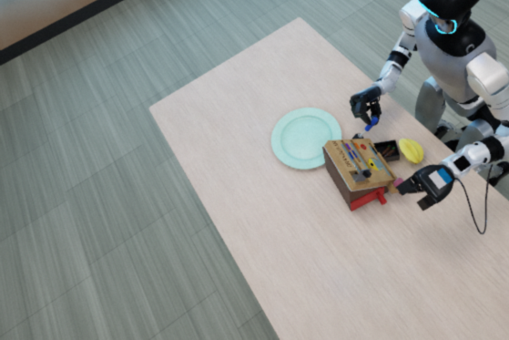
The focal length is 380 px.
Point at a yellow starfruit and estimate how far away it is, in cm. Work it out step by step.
Position in the image: (408, 150)
Edges: (400, 139), (421, 160)
Apparent span = sqrt((421 - 400)^2 + (160 - 139)^2) = 30 px
Real span: about 9.3 cm
Distance from the camera = focal length * real span / apparent span = 380 * 9.3 / 30 = 117.8 cm
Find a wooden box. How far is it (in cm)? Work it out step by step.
Position in the image: (339, 159)
Edges: (344, 139), (382, 204)
Apparent span = sqrt((382 - 344)^2 + (204 - 139)^2) = 75 px
Real span: about 22.2 cm
Distance from the camera = focal length * real span / apparent span = 380 * 22.2 / 75 = 112.5 cm
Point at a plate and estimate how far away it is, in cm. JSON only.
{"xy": [304, 124], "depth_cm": 136.7}
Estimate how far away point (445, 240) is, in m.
1.084
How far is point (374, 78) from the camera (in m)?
2.279
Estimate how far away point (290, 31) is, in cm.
164.5
